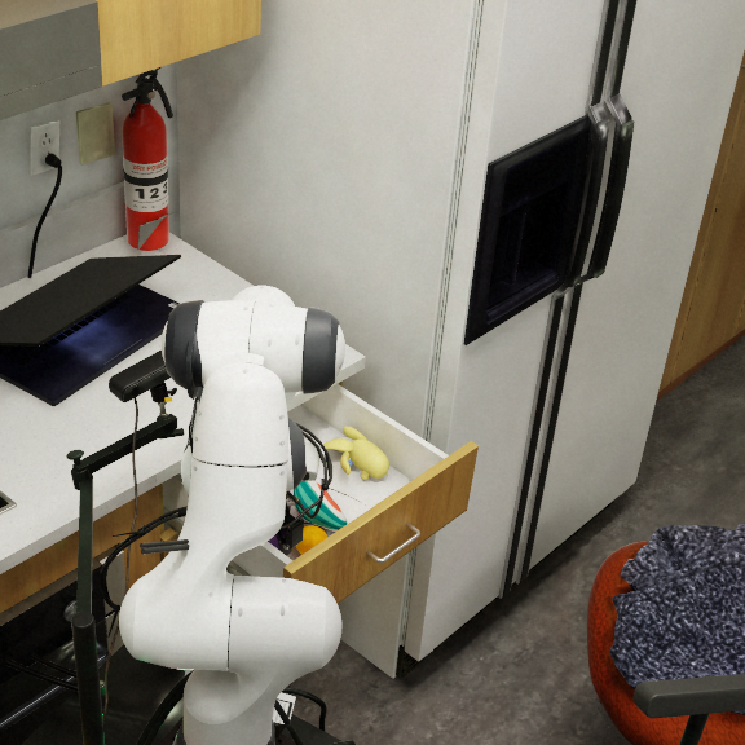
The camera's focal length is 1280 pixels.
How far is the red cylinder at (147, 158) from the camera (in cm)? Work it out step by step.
Actual size ≈ 8.4 cm
Endpoints: (123, 159), (166, 158)
Apparent size = sqrt((166 - 123)^2 + (159 - 158)^2) = 43 px
Distance = focal length * actual size / apparent size = 1280 * 8.4 / 43 = 250.0 cm
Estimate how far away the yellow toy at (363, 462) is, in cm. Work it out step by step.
Actual size ≈ 10.8 cm
Endpoints: (338, 437), (380, 478)
Apparent size = sqrt((380 - 338)^2 + (478 - 437)^2) = 59 px
Distance = focal length * actual size / apparent size = 1280 * 10.8 / 59 = 234.3 cm
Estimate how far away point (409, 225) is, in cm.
225.0
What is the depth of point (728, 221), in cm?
347.0
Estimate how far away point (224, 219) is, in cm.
262.0
